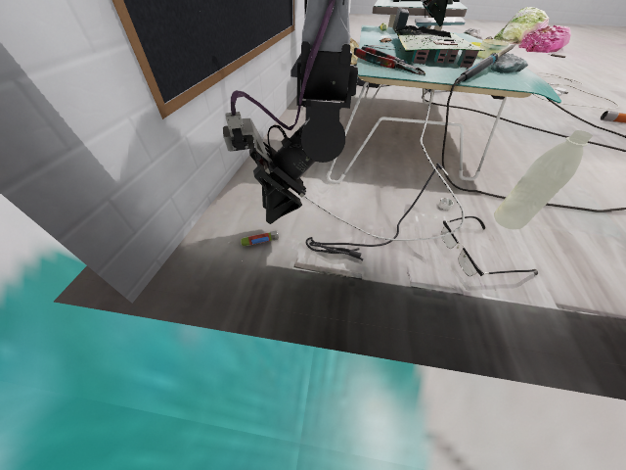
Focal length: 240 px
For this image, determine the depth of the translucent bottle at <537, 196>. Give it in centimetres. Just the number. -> 49.0
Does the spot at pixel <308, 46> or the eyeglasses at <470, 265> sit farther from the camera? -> eyeglasses at <470, 265>
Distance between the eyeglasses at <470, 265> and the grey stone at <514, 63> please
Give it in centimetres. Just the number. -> 51.3
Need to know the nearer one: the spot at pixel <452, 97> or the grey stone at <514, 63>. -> grey stone at <514, 63>
